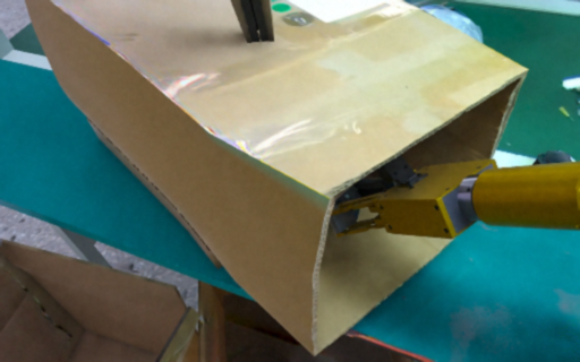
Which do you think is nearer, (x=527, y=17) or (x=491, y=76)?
(x=491, y=76)

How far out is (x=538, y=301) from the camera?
1.850ft

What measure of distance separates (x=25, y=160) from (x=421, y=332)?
2.310ft

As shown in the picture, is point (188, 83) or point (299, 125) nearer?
point (299, 125)

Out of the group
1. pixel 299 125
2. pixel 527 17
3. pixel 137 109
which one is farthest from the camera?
pixel 527 17

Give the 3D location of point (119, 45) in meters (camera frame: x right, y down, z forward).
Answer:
(-0.175, -0.139, 0.484)

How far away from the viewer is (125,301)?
3.438ft

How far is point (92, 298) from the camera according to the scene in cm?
112.7

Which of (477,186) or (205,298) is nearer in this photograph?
(477,186)

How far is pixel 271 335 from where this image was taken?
3.477ft

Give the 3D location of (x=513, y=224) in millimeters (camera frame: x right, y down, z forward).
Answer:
(178, 35, 376)

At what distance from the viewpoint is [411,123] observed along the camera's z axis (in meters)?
0.372

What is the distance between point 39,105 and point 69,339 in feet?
2.397

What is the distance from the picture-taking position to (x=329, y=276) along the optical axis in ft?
1.918

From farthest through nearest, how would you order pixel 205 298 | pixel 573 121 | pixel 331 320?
1. pixel 205 298
2. pixel 573 121
3. pixel 331 320

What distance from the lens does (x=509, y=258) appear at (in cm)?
60.3

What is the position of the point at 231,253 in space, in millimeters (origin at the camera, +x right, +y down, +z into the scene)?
(-64, 80, 519)

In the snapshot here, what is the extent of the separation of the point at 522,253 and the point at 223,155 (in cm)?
42.7

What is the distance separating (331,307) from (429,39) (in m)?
0.314

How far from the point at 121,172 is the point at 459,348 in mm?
566

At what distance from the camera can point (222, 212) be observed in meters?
0.474

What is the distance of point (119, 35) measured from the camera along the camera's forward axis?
495mm

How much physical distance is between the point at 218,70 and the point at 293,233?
6.56 inches
